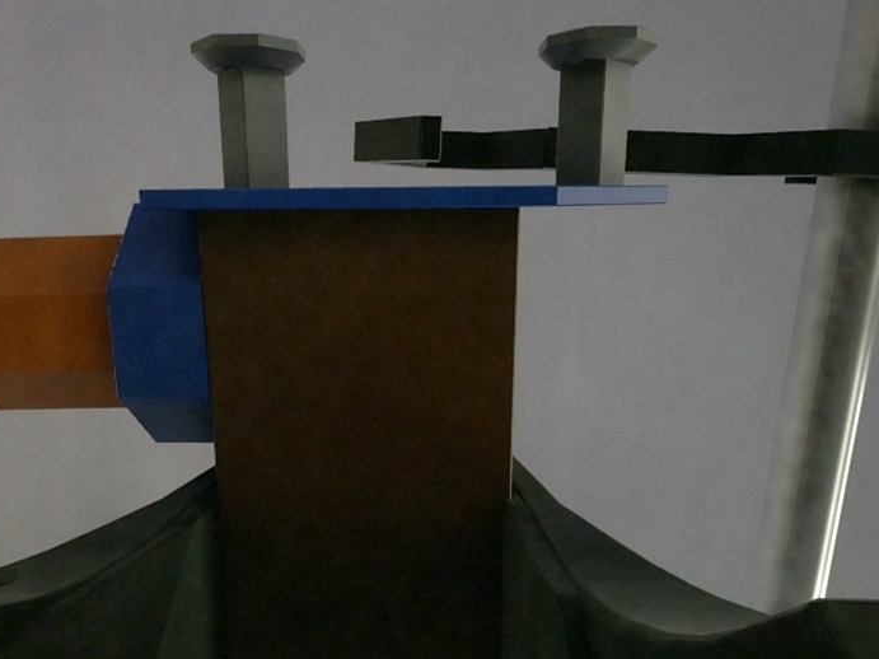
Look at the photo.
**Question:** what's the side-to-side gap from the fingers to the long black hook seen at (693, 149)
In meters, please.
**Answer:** My estimate is 0.077 meters to the right.

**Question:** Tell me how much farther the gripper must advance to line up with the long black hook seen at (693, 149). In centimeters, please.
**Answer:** That'd be 6.5 centimeters.

